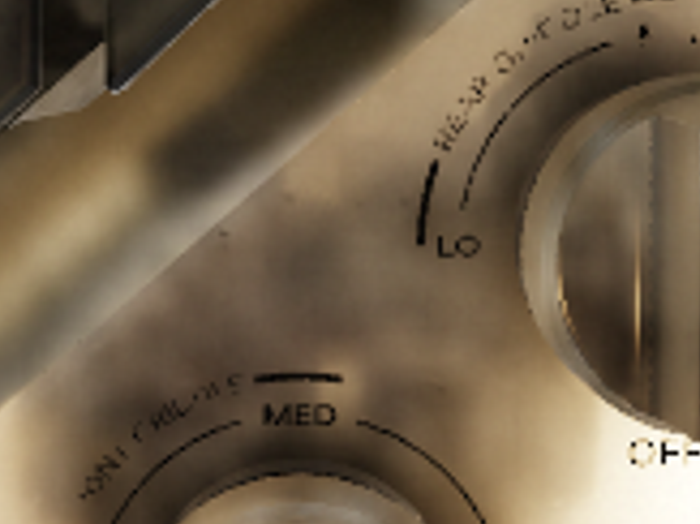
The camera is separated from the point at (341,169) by 8.0 in.
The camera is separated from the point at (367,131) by 8.0 in.
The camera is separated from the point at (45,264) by 8.4 in.
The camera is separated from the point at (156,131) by 8.5 in.
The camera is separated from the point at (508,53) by 8.0 in.
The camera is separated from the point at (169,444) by 8.2 in.
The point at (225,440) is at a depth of 8.2 in.
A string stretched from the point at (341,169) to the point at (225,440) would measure 1.5 in.
